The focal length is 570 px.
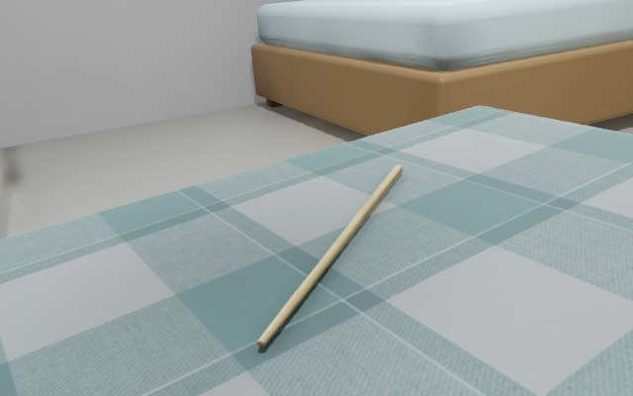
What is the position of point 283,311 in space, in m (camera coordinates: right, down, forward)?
(-0.014, 0.048, 0.242)

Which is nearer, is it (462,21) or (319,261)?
(319,261)

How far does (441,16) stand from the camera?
1571 millimetres

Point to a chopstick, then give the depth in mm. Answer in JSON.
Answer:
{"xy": [291, 303], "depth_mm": 247}

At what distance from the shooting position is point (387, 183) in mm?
366

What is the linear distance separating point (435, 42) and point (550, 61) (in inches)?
16.00

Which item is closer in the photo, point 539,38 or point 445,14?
point 445,14

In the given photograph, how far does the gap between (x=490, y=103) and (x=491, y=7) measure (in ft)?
0.884

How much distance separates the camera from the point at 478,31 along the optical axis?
1615mm

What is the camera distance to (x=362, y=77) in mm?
1920

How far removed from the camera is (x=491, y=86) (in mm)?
1656

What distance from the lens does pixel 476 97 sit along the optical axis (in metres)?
1.642

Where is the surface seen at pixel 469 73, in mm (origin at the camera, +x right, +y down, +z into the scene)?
(431, -350, 1614)

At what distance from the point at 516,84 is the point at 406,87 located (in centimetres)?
32.5

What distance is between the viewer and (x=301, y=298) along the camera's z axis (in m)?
0.253

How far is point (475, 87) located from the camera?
5.348ft

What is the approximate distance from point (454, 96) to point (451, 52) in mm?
121

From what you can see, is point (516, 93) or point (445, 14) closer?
point (445, 14)
